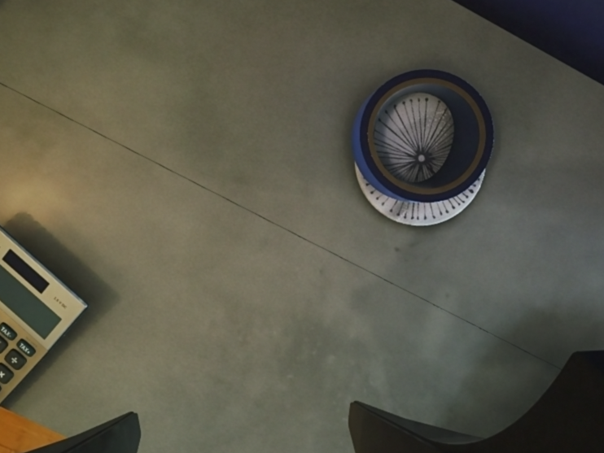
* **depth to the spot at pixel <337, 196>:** 33.5 centimeters
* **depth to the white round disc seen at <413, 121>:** 33.0 centimeters
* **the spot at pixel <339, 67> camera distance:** 32.7 centimeters
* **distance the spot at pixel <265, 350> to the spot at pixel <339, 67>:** 23.1 centimeters
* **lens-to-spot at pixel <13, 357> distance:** 29.5 centimeters
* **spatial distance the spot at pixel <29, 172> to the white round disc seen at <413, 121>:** 29.8 centimeters
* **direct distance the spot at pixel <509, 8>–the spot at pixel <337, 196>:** 22.1 centimeters
